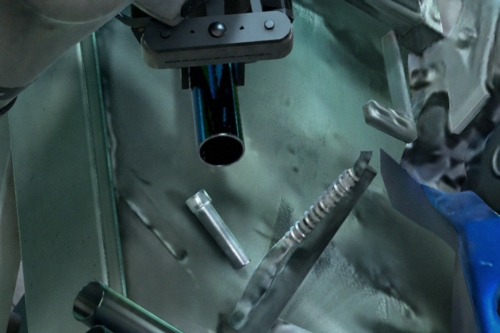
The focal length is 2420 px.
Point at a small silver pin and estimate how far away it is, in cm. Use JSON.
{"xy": [228, 245], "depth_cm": 212.1}
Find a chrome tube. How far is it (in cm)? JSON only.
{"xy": [225, 150], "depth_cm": 209.4}
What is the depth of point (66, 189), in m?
2.093
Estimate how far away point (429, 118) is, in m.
1.908
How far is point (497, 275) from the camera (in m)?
1.743
